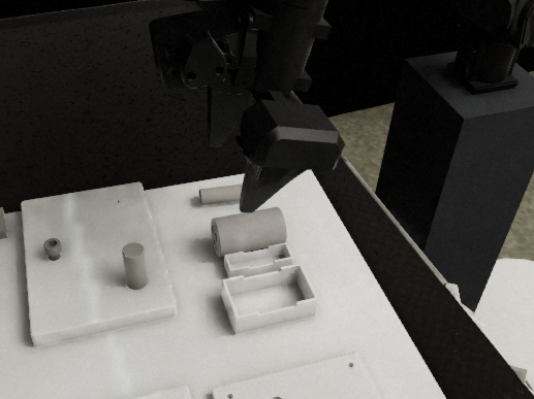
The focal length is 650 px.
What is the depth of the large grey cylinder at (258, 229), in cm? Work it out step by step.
Real span ≈ 6.2 cm
Opposite edges: (212, 238), (286, 224)
Apparent span = √((286 - 212)² + (238 - 224)²) = 75 px
Distance from the camera = focal length · real span / apparent span = 650 · 6.2 / 75 = 53.7 cm
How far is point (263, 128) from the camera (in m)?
0.408
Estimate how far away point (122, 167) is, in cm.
64.6
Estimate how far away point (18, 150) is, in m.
0.657
